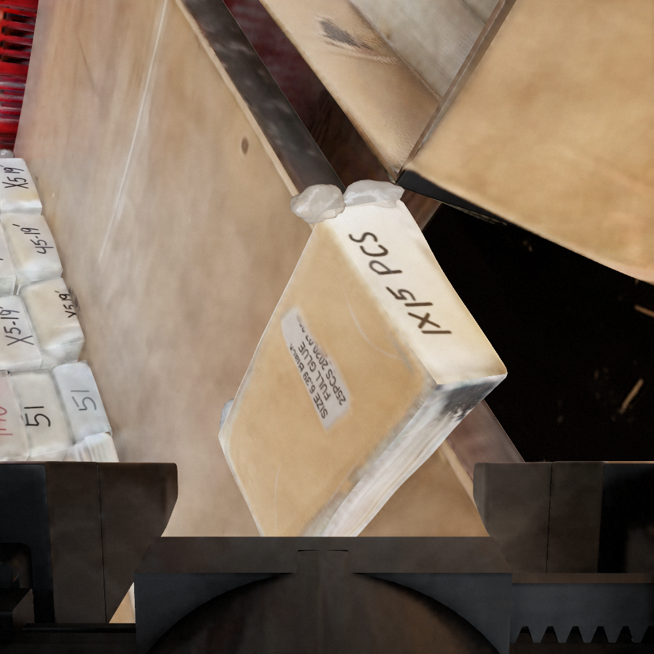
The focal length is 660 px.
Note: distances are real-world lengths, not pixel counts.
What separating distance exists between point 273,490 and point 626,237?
8.80 inches

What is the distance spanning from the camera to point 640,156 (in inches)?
12.30

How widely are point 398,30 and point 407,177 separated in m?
0.168

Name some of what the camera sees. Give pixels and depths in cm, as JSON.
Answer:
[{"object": "packet", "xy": [73, 391], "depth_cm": 64.5}]

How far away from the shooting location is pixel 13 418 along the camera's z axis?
59.7cm

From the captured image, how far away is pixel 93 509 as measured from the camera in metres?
0.136

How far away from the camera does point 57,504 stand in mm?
123

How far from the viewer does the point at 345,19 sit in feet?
1.483

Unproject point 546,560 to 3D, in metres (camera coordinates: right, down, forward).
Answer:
(0.047, 0.050, 0.141)

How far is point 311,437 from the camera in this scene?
0.953 feet

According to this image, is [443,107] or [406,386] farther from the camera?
[443,107]

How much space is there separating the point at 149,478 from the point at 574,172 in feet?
0.831

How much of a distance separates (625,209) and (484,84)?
0.323ft

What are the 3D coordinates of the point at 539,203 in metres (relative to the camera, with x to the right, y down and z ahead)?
(0.108, -0.063, 0.332)

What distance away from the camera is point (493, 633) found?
0.084m

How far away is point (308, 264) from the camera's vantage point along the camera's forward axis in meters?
0.275

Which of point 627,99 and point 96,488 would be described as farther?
point 627,99

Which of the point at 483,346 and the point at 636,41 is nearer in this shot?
the point at 483,346
